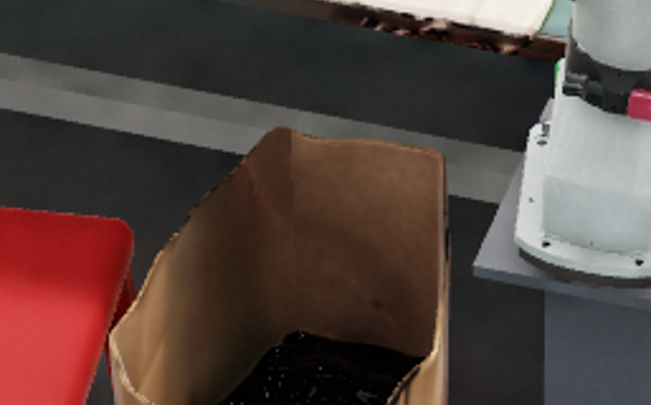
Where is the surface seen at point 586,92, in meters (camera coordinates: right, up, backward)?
(0.215, 0.091, -4.233)

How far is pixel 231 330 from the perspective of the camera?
4.908m

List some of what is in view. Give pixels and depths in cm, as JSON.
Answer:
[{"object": "brown container", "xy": [279, 401], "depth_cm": 490.0}]

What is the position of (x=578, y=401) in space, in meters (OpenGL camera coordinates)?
(0.218, -0.171, -4.411)

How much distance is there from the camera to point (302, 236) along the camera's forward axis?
4926mm

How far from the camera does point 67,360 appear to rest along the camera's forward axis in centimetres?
464.2

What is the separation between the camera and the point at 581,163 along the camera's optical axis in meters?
4.238

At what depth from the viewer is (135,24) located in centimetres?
578.2

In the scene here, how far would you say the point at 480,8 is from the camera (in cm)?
454.5

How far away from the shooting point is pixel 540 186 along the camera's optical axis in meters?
4.319

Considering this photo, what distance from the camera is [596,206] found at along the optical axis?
4233 mm
